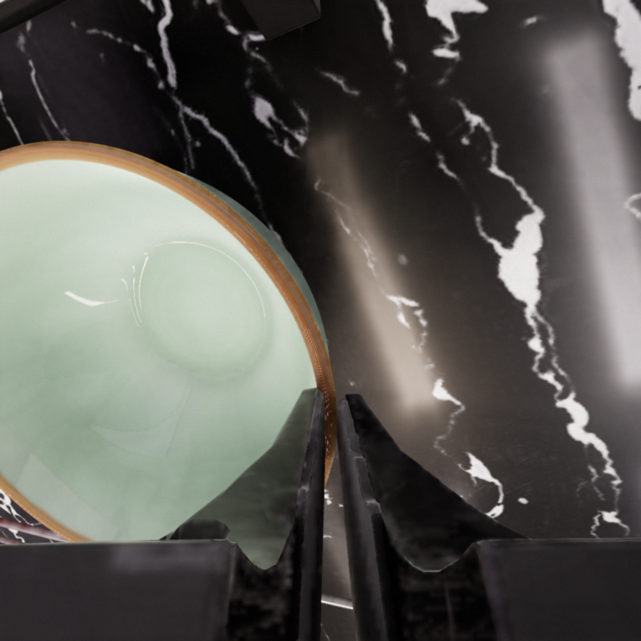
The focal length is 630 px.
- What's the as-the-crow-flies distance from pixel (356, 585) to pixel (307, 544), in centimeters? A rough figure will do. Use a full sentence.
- The distance separating pixel (356, 585) and pixel (307, 544) is roughly 3 cm.
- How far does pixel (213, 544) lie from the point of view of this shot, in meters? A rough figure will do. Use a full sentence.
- The depth of pixel (213, 544) is 0.03 m.
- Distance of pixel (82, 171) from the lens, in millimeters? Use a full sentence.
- From where the picture was taken, pixel (82, 171) is about 152 mm away.
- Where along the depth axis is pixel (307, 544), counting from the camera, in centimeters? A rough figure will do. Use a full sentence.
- In this image, the depth of pixel (307, 544) is roughly 9 cm.
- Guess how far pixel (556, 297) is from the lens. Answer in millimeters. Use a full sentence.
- The estimated depth of pixel (556, 297) from the camera is 182 mm.
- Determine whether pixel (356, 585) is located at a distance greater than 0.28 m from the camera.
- no
